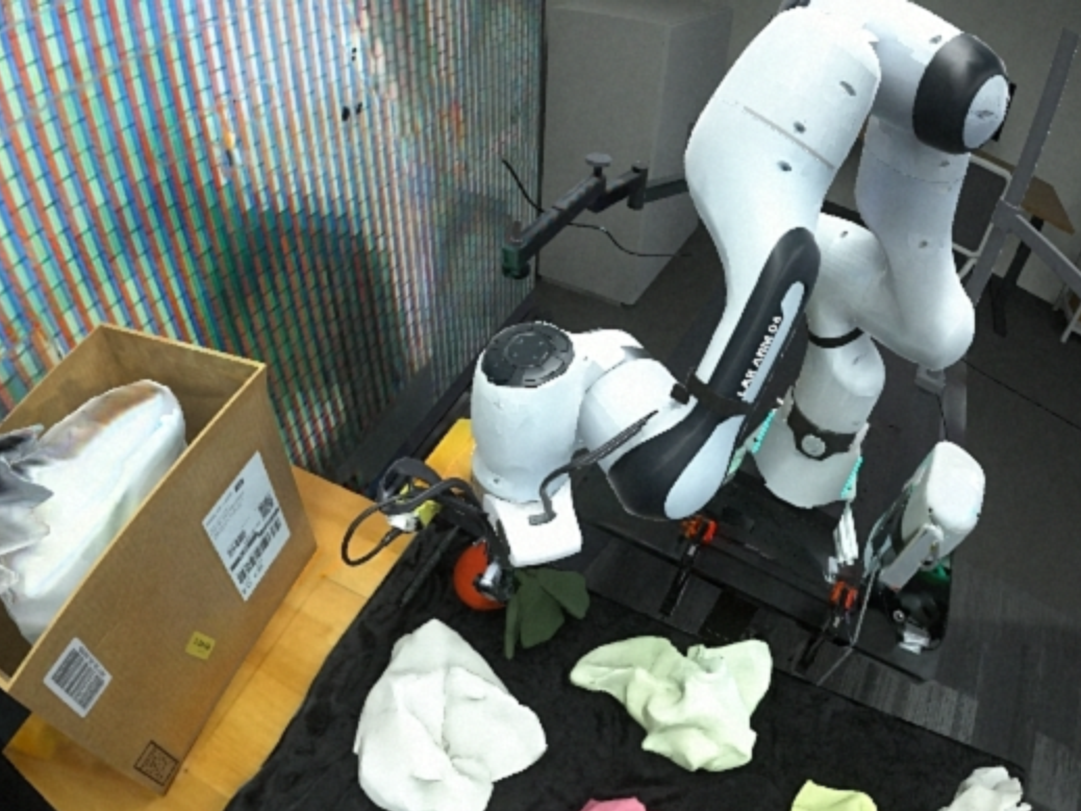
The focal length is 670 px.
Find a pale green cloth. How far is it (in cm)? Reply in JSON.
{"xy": [648, 680], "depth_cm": 70.7}
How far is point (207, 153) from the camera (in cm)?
92.7
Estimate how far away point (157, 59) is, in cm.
75.1
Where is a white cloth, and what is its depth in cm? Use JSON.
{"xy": [436, 705], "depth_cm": 68.0}
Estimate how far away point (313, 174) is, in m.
1.183
